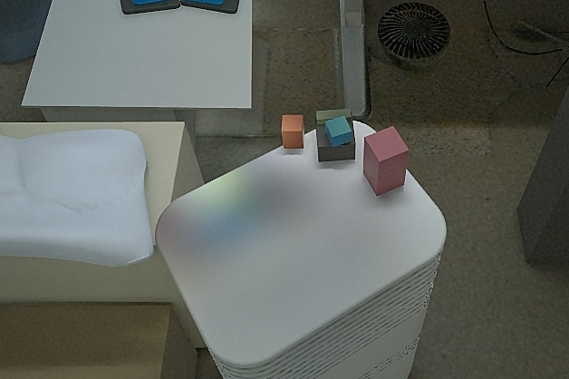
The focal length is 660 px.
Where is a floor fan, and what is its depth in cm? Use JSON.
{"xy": [408, 50], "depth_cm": 182.9}
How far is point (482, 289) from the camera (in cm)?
149.3
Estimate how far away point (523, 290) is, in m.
1.492
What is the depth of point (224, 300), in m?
0.853
